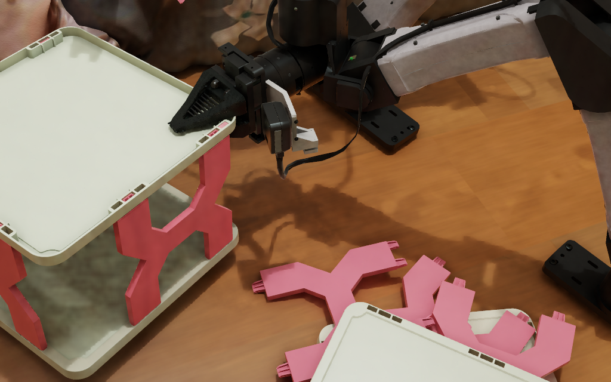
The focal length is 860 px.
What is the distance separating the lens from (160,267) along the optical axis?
91.6 centimetres

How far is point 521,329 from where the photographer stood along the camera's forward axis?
1.030 metres

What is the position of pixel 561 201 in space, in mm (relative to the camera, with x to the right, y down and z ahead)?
(360, 15, 1214)

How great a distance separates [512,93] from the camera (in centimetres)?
135.6

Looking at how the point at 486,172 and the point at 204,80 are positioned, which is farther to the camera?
the point at 486,172

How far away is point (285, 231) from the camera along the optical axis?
110.7 cm

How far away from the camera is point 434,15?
4.725 ft

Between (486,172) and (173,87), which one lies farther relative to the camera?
(486,172)

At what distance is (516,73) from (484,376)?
2.015ft

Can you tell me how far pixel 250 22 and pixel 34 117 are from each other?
431 millimetres

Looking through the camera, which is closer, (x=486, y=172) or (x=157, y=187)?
(x=157, y=187)

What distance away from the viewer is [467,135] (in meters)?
1.277

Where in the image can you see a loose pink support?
[340, 286]

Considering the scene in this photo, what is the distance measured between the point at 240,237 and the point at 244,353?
16.7cm

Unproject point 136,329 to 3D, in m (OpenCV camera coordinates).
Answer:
(-0.183, 0.150, 0.932)

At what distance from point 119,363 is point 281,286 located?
0.210m

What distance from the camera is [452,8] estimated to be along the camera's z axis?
4.738 ft

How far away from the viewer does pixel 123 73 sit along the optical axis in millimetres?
972
